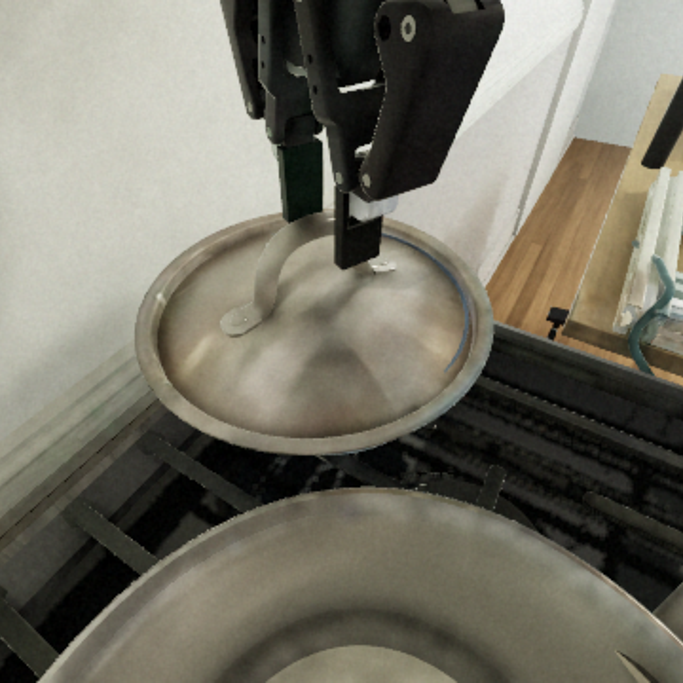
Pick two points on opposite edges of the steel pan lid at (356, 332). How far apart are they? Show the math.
Real size ≈ 18.8 cm
Opposite edges: (135, 332), (492, 332)
Apparent size = 492 − 135 = 357 px
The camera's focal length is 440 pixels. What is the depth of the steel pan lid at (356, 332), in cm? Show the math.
Depth = focal length × real size / apparent size = 440 × 18.8 / 357 = 23.2 cm
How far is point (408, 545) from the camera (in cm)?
15.1
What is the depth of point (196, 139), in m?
0.33
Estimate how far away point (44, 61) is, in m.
0.23
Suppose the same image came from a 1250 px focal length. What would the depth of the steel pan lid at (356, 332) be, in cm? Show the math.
Depth = focal length × real size / apparent size = 1250 × 18.8 / 357 = 65.8 cm
